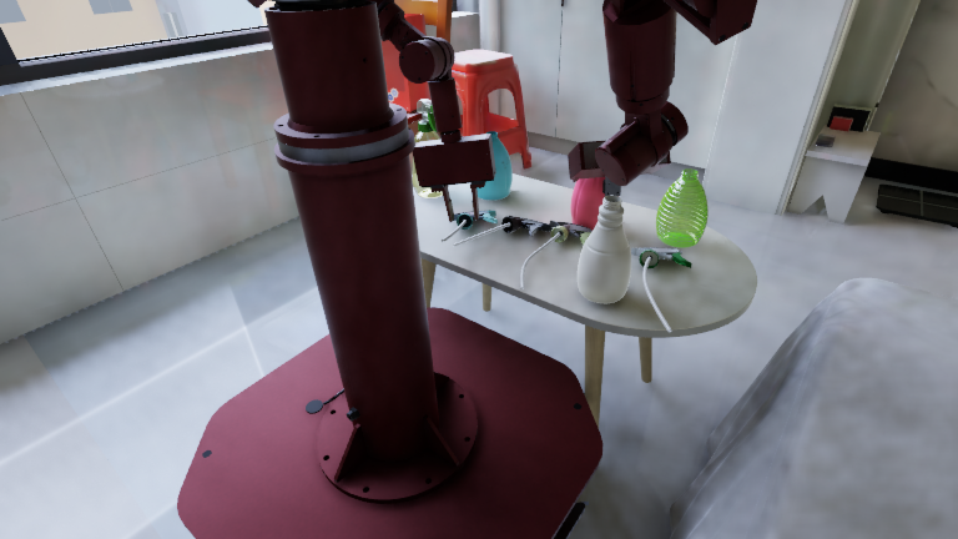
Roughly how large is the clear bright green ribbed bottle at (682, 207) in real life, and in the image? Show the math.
Actual size ≈ 12.9 cm
Edge pixels: (682, 174), (682, 248)
Apparent size = 248 − 174 = 74 px
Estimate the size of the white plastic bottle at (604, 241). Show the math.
Actual size ≈ 16.0 cm
Edge pixels: (604, 197), (604, 303)
Apparent size = 303 − 197 = 106 px
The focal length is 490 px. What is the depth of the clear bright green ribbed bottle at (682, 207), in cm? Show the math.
Depth = focal length × actual size ÷ apparent size = 490 × 12.9 ÷ 74 = 85.4 cm
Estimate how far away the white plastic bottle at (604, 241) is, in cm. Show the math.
Depth = focal length × actual size ÷ apparent size = 490 × 16.0 ÷ 106 = 74.0 cm
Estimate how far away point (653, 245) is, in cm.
90.1
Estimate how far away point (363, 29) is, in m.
0.443
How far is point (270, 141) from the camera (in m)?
1.768
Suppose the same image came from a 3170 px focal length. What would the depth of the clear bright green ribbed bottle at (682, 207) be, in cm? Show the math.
Depth = focal length × actual size ÷ apparent size = 3170 × 12.9 ÷ 74 = 552.6 cm
